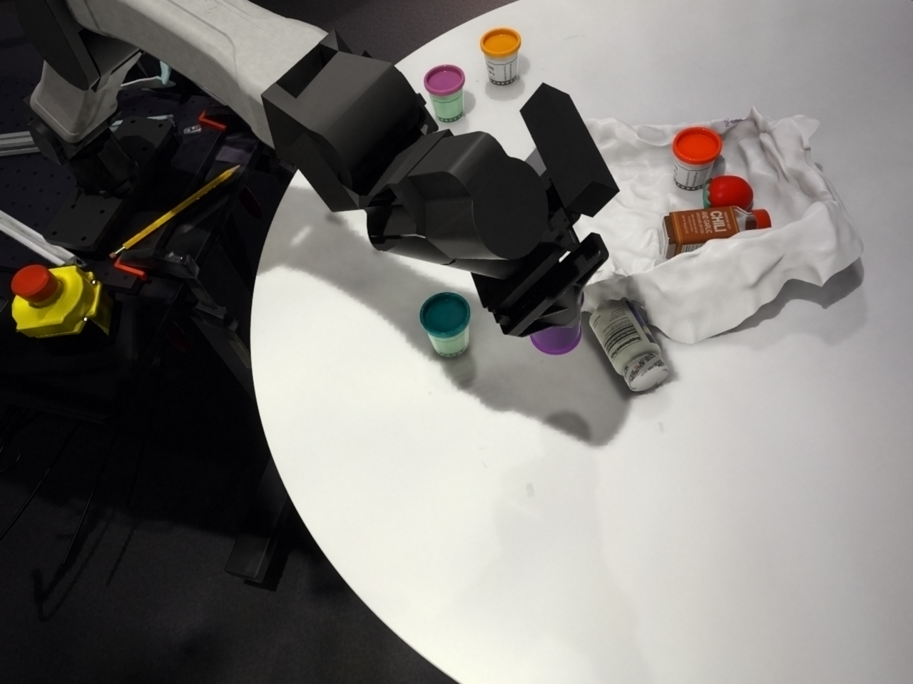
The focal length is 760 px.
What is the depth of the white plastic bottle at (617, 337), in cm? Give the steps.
Physical size ≈ 4.6 cm
Opposite edges: (602, 346), (644, 322)
Apparent size = sqrt((644 - 602)^2 + (346 - 322)^2) = 48 px
Distance = focal length * physical size / apparent size = 760 * 4.6 / 48 = 72.8 cm
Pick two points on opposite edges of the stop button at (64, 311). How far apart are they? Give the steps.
Physical size ≈ 9.2 cm
Opposite edges: (64, 267), (64, 350)
Apparent size = 350 - 267 = 83 px
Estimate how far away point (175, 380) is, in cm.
167.0
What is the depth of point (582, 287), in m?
0.546
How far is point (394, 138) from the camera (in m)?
0.459
